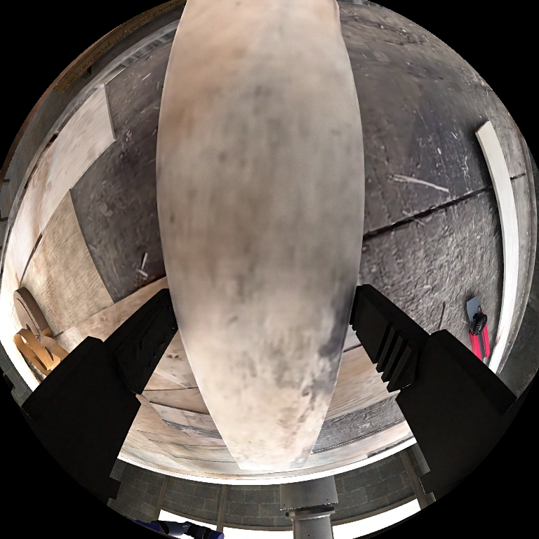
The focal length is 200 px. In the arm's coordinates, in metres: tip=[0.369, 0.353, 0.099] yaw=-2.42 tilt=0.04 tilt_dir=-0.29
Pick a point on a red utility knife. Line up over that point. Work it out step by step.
Red utility knife: pixel (481, 334)
Spot straight below the gripper: (267, 276)
Gap right in the picture ≈ 0.245 m
Gap up in the picture ≈ -0.079 m
Picture right, in the arm's axes = (cos(yaw), sin(yaw)) = (cos(-2.42), sin(-2.42)) = (-0.751, -0.661)
Picture up, in the arm's axes = (-sin(yaw), cos(yaw)) = (0.661, -0.751)
Move = gap right × picture right + gap up × picture up = 0.245 × (-0.751, -0.661) + (-0.079) × (0.661, -0.751) = (-0.236, -0.103) m
New position = tip + move = (0.369, 0.353) + (-0.236, -0.103) = (0.133, 0.250) m
Distance to move = √((-0.236)² + (-0.103)²) = 0.257 m
Lined up already (within 0.02 m)? 0.257 ≥ 0.02, so no
